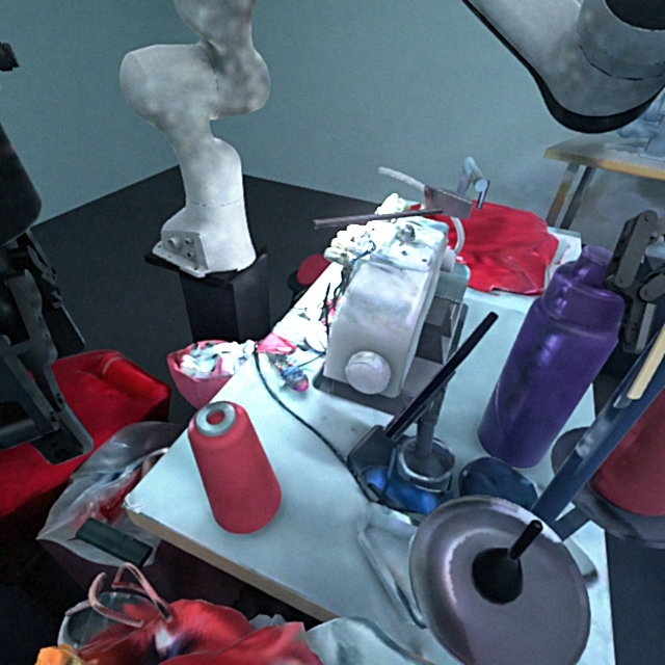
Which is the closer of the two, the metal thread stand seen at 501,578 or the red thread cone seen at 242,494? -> Should be the metal thread stand.
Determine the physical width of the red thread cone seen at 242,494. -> Something like 6.7 cm.
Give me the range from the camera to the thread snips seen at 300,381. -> About 62.2 cm.
